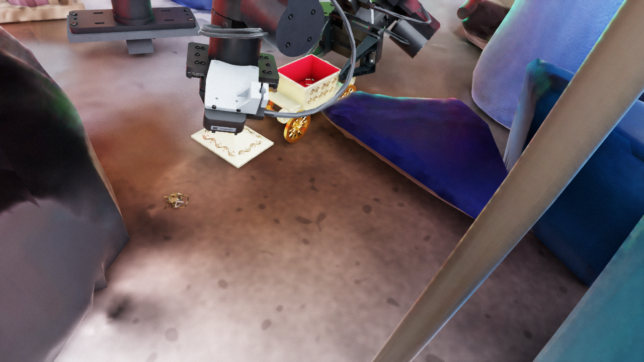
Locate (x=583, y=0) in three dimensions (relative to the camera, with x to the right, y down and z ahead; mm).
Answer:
(304, -209, 462)

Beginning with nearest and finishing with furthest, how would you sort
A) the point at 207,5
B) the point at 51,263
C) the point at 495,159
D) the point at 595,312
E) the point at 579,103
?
the point at 579,103 → the point at 595,312 → the point at 51,263 → the point at 495,159 → the point at 207,5

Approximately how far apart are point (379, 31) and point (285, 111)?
0.211 m

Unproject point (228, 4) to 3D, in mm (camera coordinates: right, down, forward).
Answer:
(-93, -176, 397)

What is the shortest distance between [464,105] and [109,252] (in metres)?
0.552

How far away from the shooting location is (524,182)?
0.176 metres

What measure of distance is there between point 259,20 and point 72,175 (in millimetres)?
213

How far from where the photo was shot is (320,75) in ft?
2.162

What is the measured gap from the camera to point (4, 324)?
29.5 cm

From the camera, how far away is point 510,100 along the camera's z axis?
65.6 centimetres

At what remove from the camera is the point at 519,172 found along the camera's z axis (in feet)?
0.584

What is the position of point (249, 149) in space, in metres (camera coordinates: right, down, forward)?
(-0.106, -0.046, 0.585)

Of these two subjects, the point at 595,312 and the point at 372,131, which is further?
the point at 372,131

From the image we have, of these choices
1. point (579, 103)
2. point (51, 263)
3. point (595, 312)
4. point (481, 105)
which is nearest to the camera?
point (579, 103)

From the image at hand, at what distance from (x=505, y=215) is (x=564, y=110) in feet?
0.179

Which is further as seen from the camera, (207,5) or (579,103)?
(207,5)

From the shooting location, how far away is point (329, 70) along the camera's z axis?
2.114 feet

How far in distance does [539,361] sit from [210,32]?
0.396 m

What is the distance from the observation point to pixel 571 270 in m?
0.509

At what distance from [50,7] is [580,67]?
0.936 m

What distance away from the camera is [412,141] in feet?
1.855

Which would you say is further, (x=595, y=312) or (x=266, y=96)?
(x=266, y=96)

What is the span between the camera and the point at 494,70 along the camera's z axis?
66.6 cm
